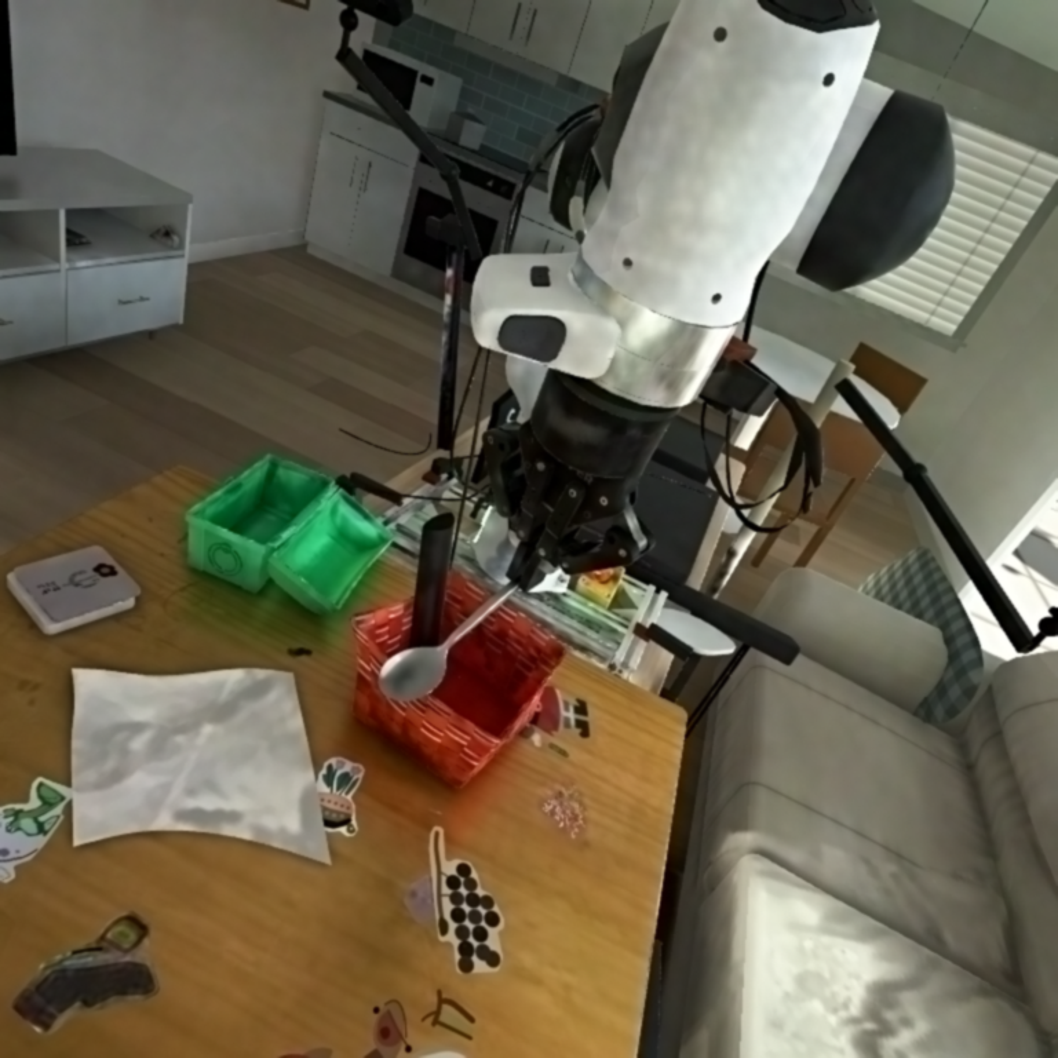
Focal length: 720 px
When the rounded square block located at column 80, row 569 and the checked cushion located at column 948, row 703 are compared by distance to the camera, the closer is the rounded square block.
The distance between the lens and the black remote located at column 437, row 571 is 60 centimeters.
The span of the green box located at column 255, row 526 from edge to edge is 16 centimeters.
